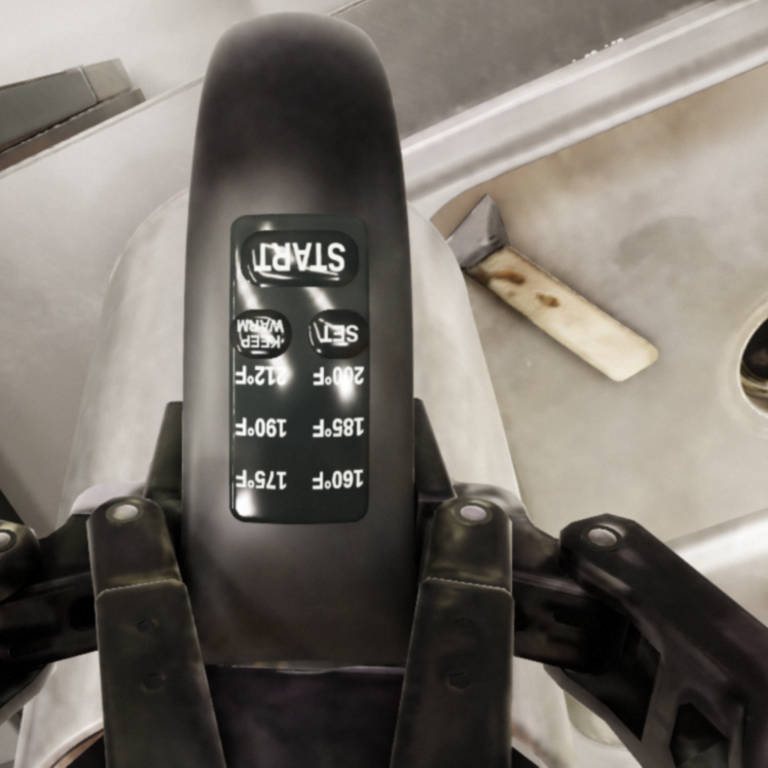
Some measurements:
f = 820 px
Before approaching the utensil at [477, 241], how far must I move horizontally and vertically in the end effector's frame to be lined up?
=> right 11.6 cm and down 5.3 cm
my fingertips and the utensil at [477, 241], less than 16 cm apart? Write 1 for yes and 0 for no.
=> 0
